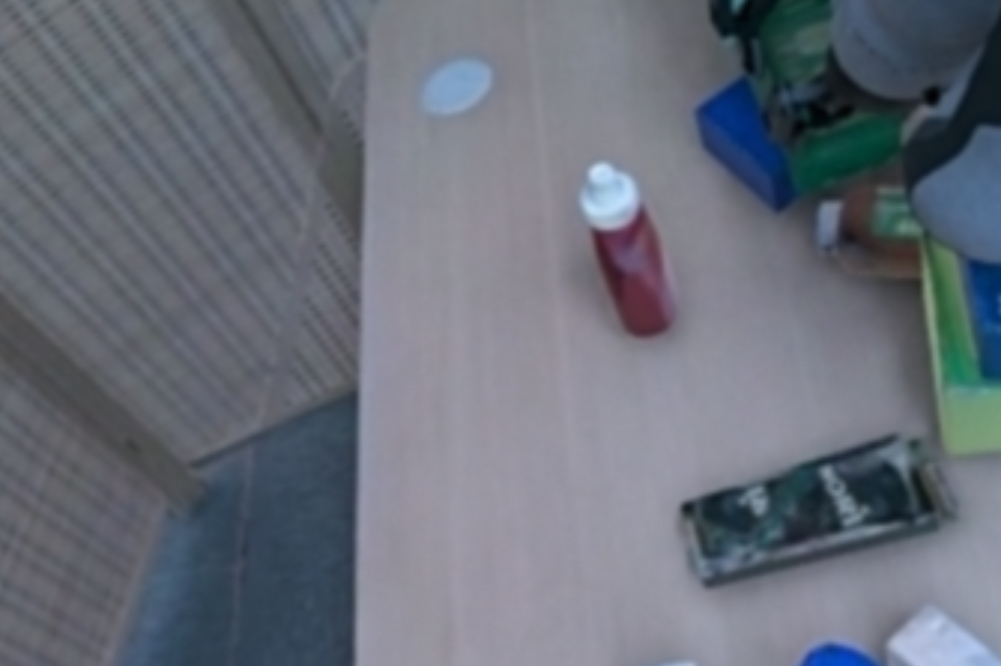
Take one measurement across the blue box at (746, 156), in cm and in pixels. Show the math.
Real span: about 11.0 cm
Edge pixels: (716, 95), (774, 212)
Apparent span = sqrt((774 - 716)^2 + (212 - 95)^2) = 131 px
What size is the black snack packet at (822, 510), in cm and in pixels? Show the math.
Real span: about 17.6 cm
Edge pixels: (690, 550), (943, 474)
Apparent span = sqrt((943 - 690)^2 + (550 - 474)^2) = 264 px
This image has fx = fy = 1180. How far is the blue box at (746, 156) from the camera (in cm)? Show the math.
Distance = focal length * real span / apparent span = 1180 * 11.0 / 131 = 99.1 cm
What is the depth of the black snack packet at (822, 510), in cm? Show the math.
Distance = focal length * real span / apparent span = 1180 * 17.6 / 264 = 78.7 cm
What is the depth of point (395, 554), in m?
0.907
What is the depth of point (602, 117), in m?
1.075
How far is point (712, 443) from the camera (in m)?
0.864
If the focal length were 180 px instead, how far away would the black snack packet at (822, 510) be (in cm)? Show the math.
Distance = focal length * real span / apparent span = 180 * 17.6 / 264 = 12.0 cm
